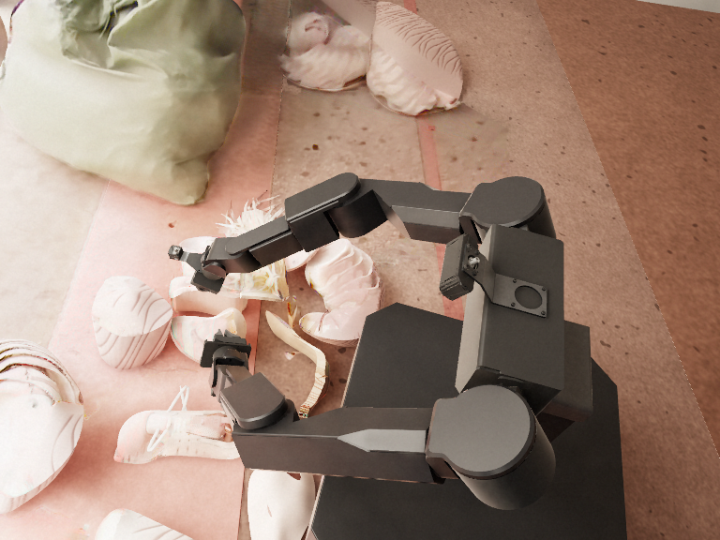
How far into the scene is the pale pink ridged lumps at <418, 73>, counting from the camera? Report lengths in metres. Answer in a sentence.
The pale pink ridged lumps at <418, 73> sits about 2.27 m away.
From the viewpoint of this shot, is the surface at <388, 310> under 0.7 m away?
no
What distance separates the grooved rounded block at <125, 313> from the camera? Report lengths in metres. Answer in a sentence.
It's roughly 1.31 m from the lens.
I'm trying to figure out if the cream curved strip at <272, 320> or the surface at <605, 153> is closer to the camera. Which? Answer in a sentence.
The cream curved strip at <272, 320> is in front.
